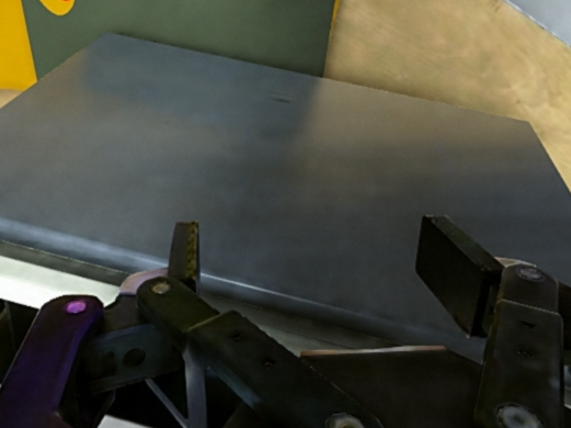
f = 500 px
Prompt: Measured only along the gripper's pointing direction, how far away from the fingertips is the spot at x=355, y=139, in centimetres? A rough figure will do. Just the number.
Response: 18

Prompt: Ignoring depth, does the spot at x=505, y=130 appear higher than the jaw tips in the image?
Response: yes

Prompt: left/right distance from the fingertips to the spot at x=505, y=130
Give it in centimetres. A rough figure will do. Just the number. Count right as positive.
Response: +21

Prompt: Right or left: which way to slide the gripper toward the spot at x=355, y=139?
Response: right

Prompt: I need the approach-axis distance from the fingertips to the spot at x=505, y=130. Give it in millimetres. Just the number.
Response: 228

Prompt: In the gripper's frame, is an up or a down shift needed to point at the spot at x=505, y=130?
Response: down

